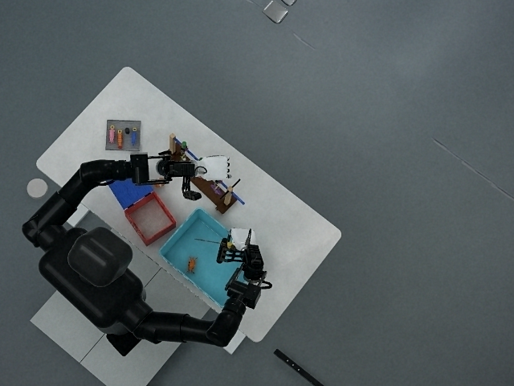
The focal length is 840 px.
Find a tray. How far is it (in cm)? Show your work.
Position in the image: (124, 128)
Endpoints: (106, 134), (140, 136)
Size in pixels = sqrt((140 - 106)**2 + (136 - 134)**2) = 34 px
Real size ~ 12.9 cm
Depth = focal length * real size / size in pixels = 840 * 12.9 / 34 = 318.7 cm
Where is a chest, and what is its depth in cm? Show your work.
Position in the image: (152, 214)
Endpoints: (126, 217), (157, 195)
Size in pixels = sqrt((157 - 126)**2 + (217 - 195)**2) = 38 px
Real size ~ 13.7 cm
Depth = focal length * real size / size in pixels = 840 * 13.7 / 38 = 302.8 cm
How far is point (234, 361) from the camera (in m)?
3.714
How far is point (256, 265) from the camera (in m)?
2.659
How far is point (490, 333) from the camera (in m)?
3.862
